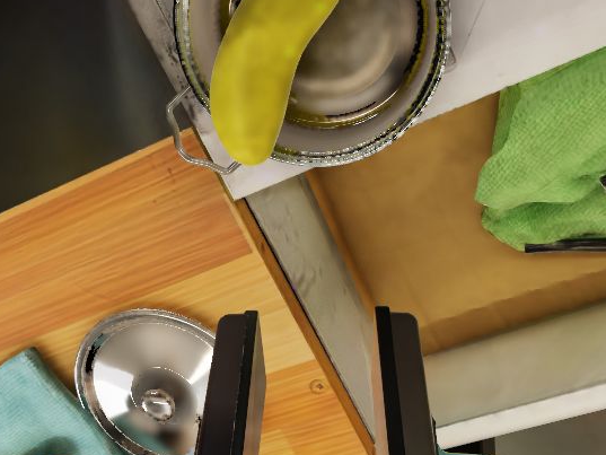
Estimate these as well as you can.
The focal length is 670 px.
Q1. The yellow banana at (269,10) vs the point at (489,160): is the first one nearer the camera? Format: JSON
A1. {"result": true}

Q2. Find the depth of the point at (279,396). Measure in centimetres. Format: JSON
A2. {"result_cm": 33.4}

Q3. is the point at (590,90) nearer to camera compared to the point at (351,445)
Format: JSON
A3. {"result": true}

